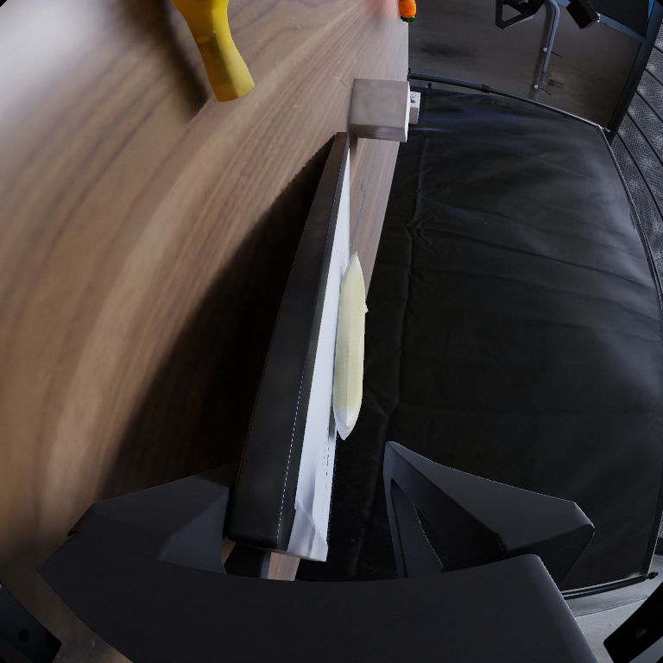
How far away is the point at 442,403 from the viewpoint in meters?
0.58

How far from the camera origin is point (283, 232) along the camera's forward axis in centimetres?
18.0

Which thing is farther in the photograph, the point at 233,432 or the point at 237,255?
the point at 233,432

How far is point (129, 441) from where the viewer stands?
0.278ft

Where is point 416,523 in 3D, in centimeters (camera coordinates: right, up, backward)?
(2.6, -5.9, -8.3)

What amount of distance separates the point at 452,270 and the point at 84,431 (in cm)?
70.1

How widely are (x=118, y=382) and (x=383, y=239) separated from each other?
702 mm

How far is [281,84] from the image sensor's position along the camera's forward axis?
129 millimetres

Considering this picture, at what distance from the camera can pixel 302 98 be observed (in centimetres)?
15.6

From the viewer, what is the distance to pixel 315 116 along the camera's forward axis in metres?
0.18

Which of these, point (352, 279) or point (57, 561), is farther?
point (352, 279)

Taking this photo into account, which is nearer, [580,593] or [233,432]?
[233,432]

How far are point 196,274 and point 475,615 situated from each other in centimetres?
12.0

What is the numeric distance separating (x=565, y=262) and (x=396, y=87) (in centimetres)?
66.4

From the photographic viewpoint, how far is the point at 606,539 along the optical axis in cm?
42.4

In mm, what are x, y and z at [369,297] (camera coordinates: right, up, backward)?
(79, 72, -667)

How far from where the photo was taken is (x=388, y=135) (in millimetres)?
282

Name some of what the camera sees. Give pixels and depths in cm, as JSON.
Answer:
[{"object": "small whiteboard", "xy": [303, 480], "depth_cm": 8.6}, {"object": "block", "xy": [369, 100], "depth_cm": 24.9}, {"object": "yellow toy banana", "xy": [211, 32], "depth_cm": 5.6}]
